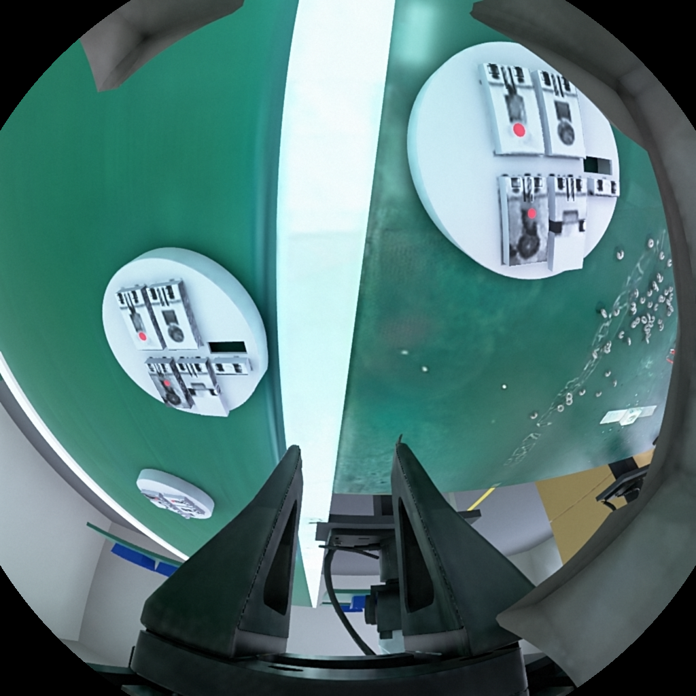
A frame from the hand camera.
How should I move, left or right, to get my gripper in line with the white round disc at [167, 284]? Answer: left
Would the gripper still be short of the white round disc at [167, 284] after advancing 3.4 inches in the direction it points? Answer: no
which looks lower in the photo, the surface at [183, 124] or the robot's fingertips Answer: the robot's fingertips
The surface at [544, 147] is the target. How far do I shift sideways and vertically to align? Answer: right 2.9 inches and up 4.5 inches
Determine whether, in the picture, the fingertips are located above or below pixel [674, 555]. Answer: above
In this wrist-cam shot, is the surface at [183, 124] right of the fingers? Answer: no
